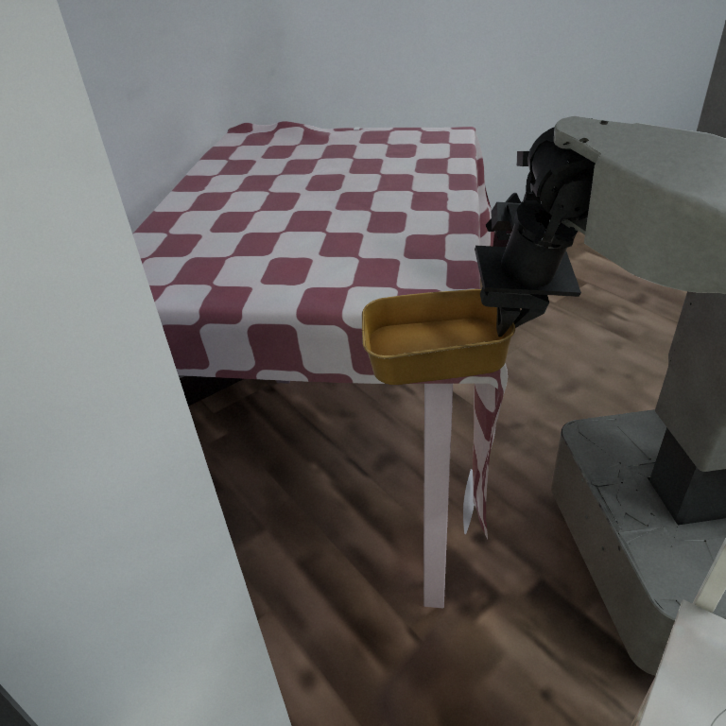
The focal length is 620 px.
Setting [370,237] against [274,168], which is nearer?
[370,237]

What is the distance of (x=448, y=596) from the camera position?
136.8cm

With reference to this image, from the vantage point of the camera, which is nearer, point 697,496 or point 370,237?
point 370,237

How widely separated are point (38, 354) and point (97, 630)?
1.126 feet

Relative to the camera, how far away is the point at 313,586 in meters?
1.409

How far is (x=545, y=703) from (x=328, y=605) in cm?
47.7

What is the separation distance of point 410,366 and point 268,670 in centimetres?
54.5

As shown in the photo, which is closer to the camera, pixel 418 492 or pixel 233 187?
pixel 233 187

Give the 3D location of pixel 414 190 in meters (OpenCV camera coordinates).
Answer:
(0.099, -0.331, 1.194)

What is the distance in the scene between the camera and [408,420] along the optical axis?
1816 mm

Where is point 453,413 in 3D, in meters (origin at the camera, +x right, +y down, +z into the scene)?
(0.265, 0.148, 1.826)

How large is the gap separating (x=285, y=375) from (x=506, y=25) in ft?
5.468

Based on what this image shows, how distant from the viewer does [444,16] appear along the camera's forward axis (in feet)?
6.131

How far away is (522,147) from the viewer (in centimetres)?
236.1

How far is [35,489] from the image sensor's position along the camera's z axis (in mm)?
541

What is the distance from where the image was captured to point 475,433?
1050 mm

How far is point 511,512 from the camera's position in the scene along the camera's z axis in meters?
1.532
